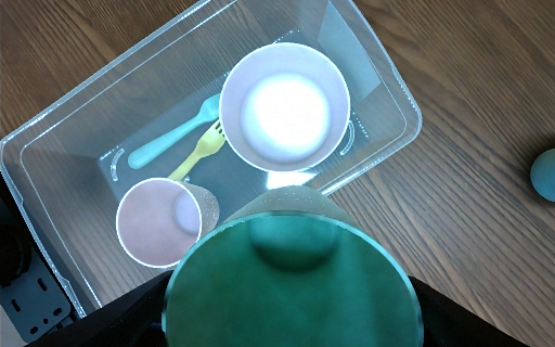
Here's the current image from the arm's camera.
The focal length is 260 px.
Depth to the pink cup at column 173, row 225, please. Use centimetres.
approx. 30 centimetres
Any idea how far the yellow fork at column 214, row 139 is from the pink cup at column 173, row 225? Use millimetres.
approx. 107 millimetres
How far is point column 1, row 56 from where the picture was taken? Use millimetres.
approx. 336 millimetres
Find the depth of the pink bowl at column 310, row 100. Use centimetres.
approx. 28 centimetres
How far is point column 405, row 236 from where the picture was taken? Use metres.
approx. 0.29 metres
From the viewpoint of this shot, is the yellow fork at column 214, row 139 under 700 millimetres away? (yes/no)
yes
